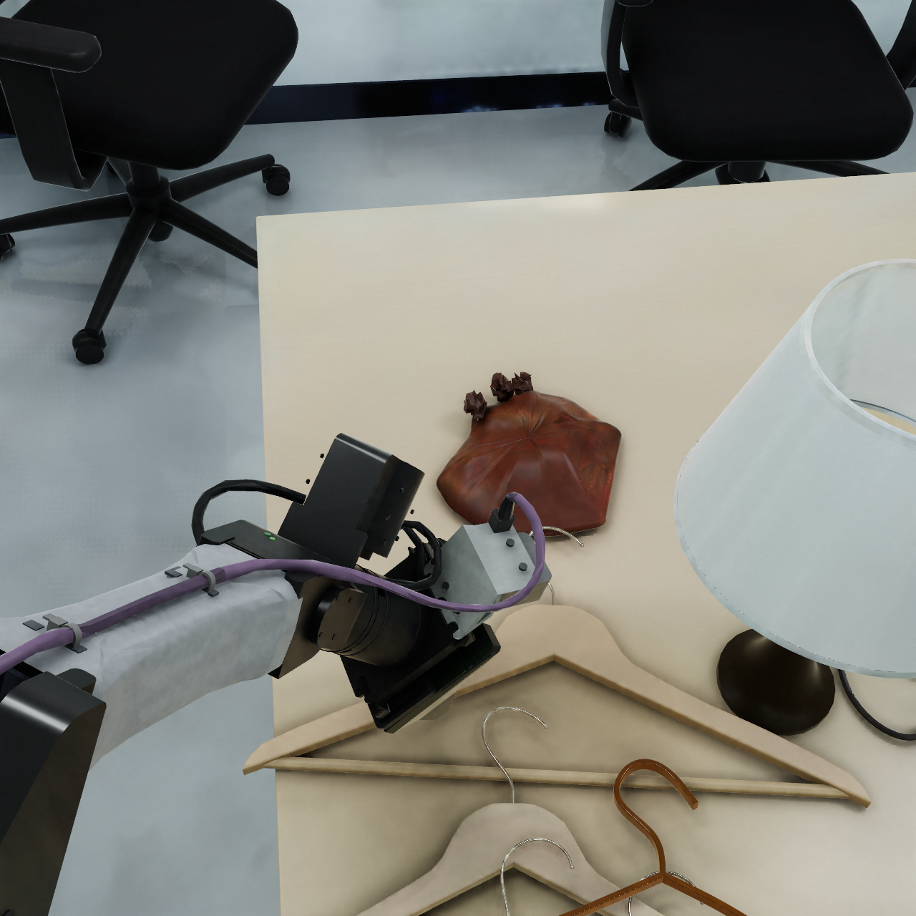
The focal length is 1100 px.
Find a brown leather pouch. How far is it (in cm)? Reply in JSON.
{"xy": [502, 450], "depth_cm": 96.7}
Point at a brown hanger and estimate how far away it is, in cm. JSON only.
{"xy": [627, 889], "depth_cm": 72.5}
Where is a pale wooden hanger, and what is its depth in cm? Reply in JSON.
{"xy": [587, 647], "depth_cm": 86.3}
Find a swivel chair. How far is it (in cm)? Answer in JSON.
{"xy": [67, 110], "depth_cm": 180.8}
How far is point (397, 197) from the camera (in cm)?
243.0
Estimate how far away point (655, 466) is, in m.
1.00
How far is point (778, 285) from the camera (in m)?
1.16
